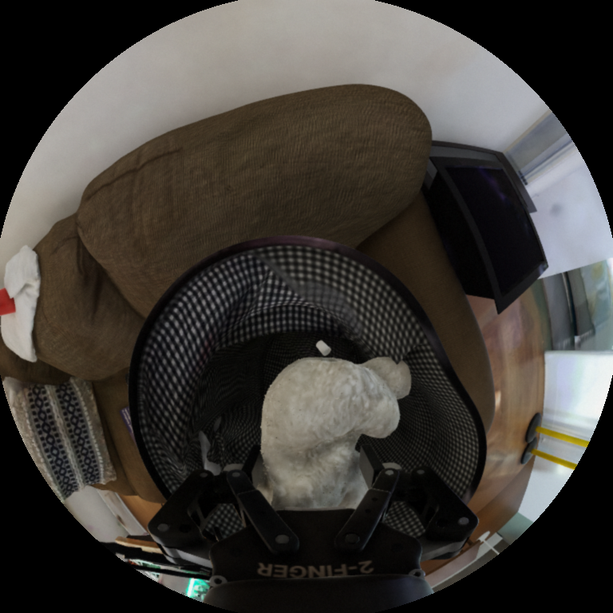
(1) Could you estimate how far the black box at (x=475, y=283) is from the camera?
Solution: 38 centimetres
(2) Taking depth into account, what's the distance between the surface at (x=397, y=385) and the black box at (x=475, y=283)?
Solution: 39 centimetres
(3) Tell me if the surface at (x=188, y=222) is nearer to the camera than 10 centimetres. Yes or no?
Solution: No
